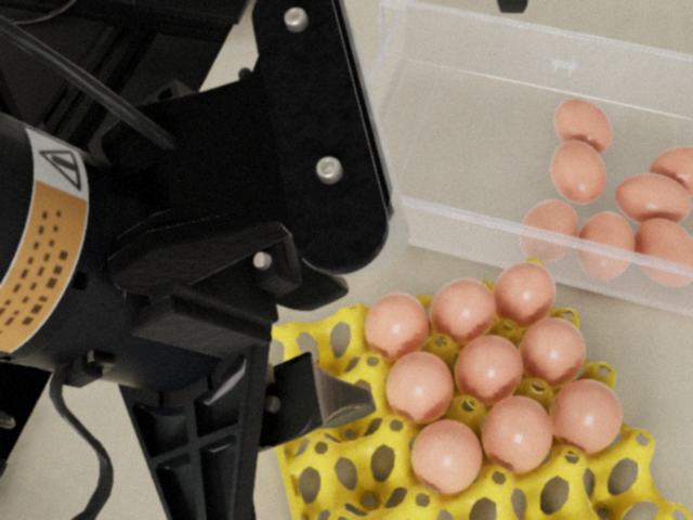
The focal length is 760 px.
Based on this photo, what's the distance between the brown egg at (466, 313) and pixel (197, 316) in cm? Approximately 33.1 cm.
Based on this photo, what's the distance between pixel (180, 346) and pixel (41, 414) in cm? Approximately 37.2 cm.
Based on this photo, what's the distance between pixel (107, 426) and pixel (674, 417) in cm? Approximately 39.0 cm.
Based on this photo, what's the distance between pixel (316, 449) and pixel (345, 451) in cm? Approximately 4.5 cm.
I'm trying to figure out if pixel (674, 417) or pixel (197, 316) is closer to the camera. Which? Pixel (197, 316).
